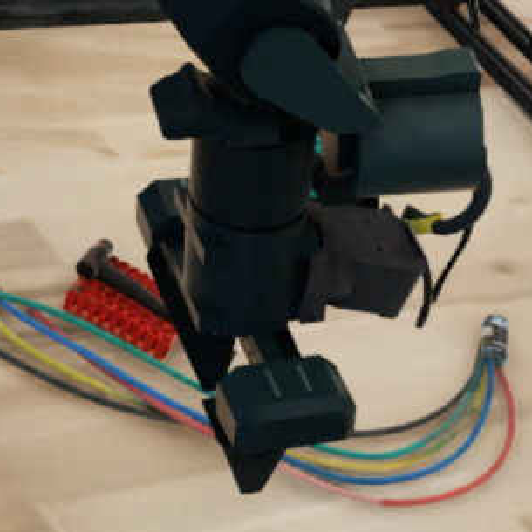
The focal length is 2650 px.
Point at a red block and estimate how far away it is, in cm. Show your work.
Pixel: (131, 323)
Opposite edges: (69, 288), (172, 343)
Apparent size = sqrt((172 - 69)**2 + (343 - 288)**2) = 117 px
Physical size ~ 6.8 cm
Depth = focal length * physical size / apparent size = 2650 * 6.8 / 117 = 154.0 cm
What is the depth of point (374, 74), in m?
1.21
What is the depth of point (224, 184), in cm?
120.6
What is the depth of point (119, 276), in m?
1.57
